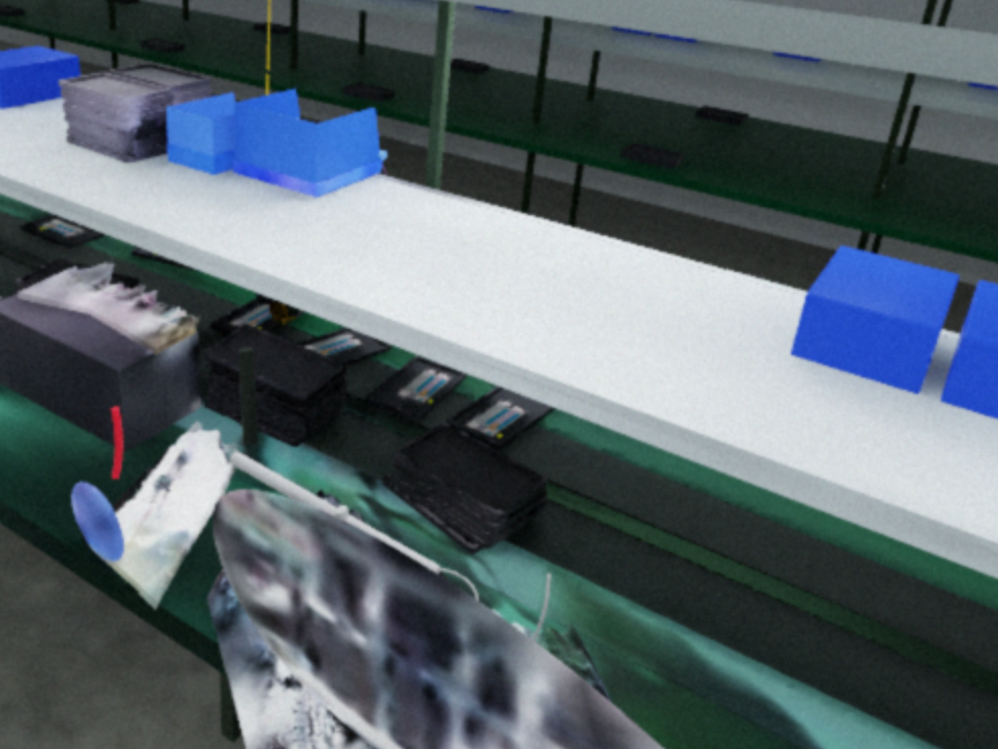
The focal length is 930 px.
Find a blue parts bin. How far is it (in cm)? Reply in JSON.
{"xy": [351, 147], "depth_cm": 221.0}
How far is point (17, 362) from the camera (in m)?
2.106
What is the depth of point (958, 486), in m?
1.265
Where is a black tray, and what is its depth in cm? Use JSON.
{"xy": [276, 364], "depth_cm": 208.8}
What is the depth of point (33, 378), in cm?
208.8
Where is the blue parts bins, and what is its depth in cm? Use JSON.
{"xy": [195, 124], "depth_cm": 223.8}
